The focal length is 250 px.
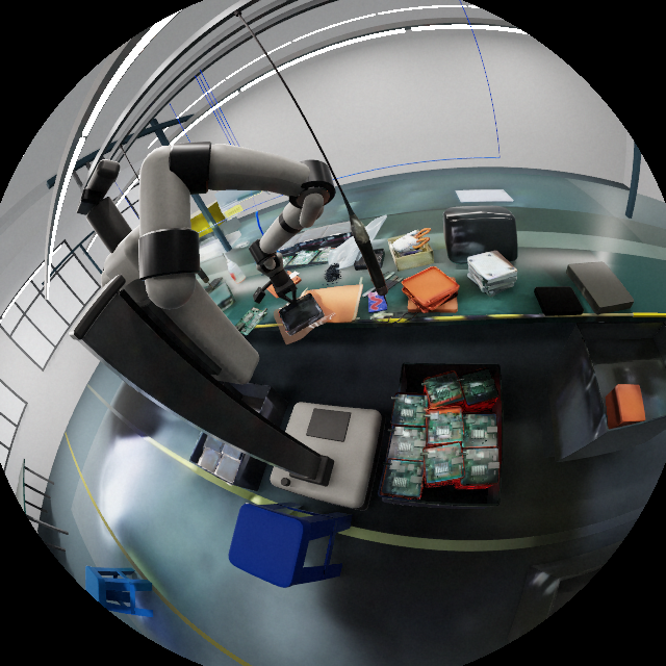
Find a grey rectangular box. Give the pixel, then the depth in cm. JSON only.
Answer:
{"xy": [588, 280], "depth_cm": 45.9}

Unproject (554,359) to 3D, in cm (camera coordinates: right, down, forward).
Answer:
(130.7, 15.7, 103.5)

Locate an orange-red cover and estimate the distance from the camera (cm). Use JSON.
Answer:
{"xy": [427, 285], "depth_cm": 66.9}

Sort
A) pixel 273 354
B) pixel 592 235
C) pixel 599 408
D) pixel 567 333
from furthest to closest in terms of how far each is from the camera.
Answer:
pixel 273 354, pixel 567 333, pixel 592 235, pixel 599 408

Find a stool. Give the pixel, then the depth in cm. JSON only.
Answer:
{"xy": [262, 555], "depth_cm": 57.0}

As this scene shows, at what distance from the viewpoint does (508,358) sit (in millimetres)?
1177

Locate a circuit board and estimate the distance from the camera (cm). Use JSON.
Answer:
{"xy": [478, 435], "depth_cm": 64.9}

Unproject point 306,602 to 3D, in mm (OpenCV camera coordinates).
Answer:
(-128, 1298, 667)

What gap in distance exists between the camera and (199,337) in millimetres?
422

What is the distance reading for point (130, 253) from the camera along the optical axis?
0.279m

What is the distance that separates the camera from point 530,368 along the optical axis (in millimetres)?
1078

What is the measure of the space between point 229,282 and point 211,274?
0.380m

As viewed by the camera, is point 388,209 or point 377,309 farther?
point 388,209

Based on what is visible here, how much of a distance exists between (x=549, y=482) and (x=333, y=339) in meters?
1.610

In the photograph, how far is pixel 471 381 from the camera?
77.1cm

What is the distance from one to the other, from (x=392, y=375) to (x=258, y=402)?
2.975 feet

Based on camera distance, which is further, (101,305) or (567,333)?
(567,333)

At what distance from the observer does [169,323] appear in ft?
1.238

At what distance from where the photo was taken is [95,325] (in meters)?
0.251

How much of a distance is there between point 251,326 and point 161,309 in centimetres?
52.5

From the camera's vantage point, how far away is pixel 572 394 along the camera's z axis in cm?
56.5
